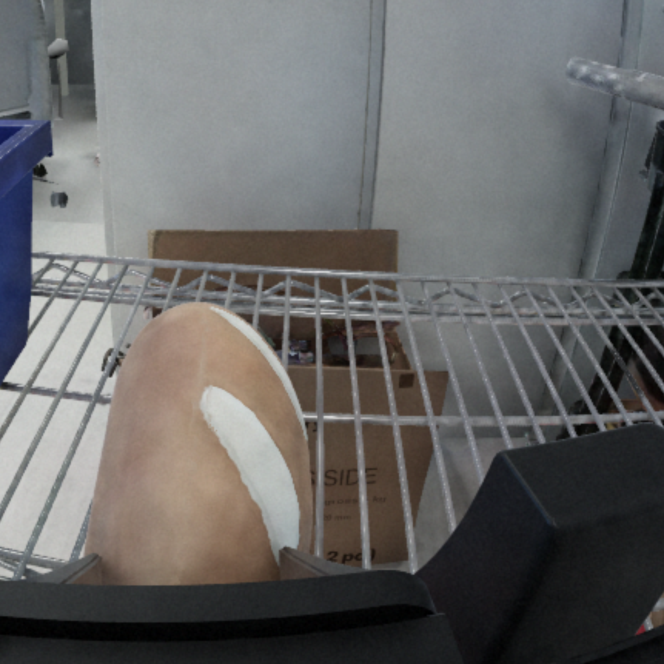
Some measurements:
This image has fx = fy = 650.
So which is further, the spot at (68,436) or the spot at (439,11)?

The spot at (68,436), by depth.

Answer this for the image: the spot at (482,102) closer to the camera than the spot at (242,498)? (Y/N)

N.

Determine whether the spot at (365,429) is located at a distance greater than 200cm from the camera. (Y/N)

N.

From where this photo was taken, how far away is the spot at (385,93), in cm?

101cm from the camera.

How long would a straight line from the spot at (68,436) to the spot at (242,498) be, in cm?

127cm

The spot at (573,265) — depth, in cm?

It's roughly 120cm from the lens.

